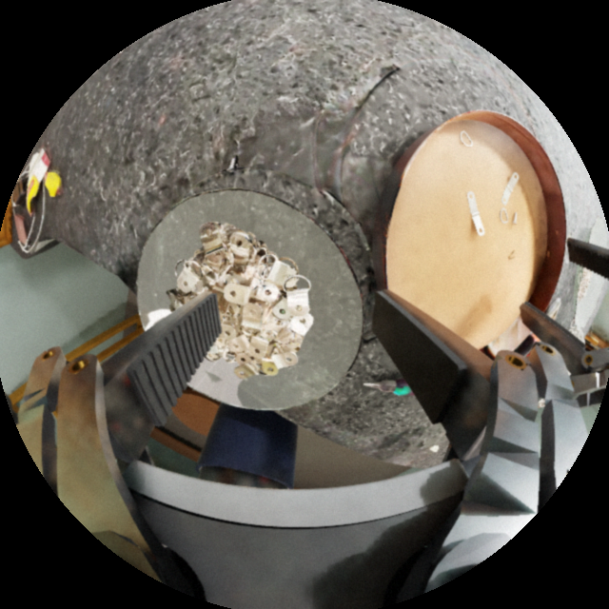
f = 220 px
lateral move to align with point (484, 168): 15.0 cm right
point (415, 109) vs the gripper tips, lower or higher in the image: higher
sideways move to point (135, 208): 14.6 cm left
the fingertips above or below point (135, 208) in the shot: below
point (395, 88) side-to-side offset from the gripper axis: 7.1 cm right
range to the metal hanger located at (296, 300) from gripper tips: 3.2 cm
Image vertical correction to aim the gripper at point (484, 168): up
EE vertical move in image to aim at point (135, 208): up
